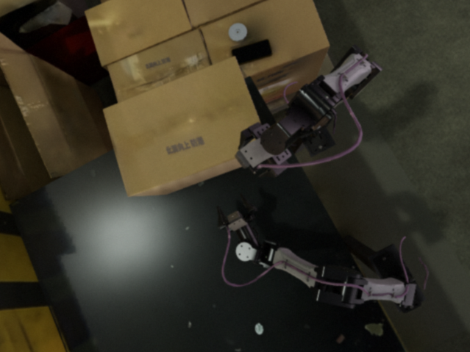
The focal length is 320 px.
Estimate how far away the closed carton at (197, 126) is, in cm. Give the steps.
Actual size ≈ 44.4 cm
Edge pixels: (116, 157), (254, 105)
Size in the image = sqrt((254 - 116)^2 + (157 - 105)^2) = 147 px
Distance = focal length * actual size / size in the image = 320 * 44.4 / 147 = 96.7 cm
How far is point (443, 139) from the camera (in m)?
1.842
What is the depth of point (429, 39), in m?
1.910
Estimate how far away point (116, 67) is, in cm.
142.2
